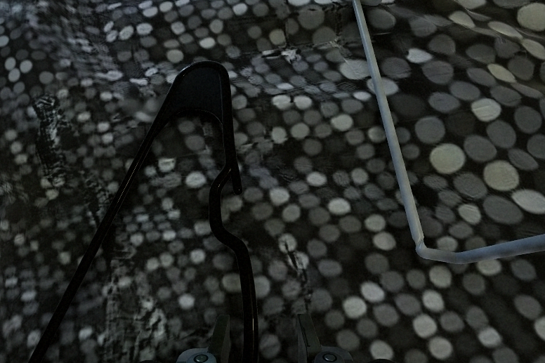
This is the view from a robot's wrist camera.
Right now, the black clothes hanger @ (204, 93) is 6.3 inches from the gripper tips.
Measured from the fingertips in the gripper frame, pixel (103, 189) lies 4.3 inches to the left, 2.9 inches up and 1.9 inches forward.
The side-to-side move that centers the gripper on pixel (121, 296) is 3.4 inches to the left.
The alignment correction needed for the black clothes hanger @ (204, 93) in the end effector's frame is 1.7 inches to the left and 5.6 inches up.
